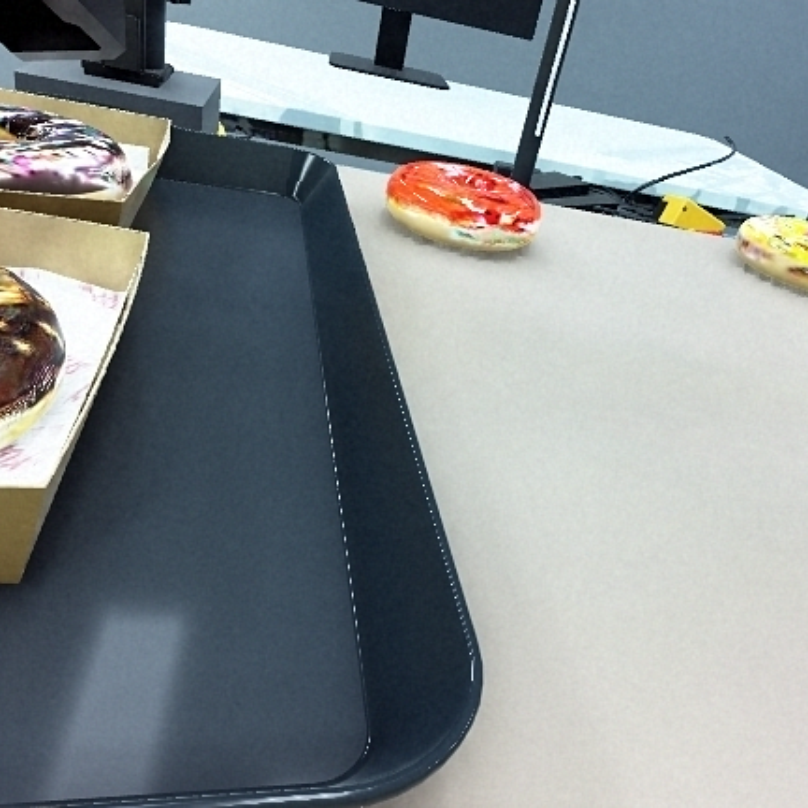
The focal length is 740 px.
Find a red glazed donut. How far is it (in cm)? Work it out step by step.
Pixel: (481, 204)
Edges: (387, 187), (540, 225)
Size in pixels = √((540 - 387)² + (225 - 187)²) = 158 px
Physical size ≈ 9.2 cm
Distance from the camera = focal length · physical size / size in pixels = 740 · 9.2 / 158 = 43.1 cm
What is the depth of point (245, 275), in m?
0.326
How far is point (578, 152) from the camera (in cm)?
117.5
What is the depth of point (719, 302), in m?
0.447
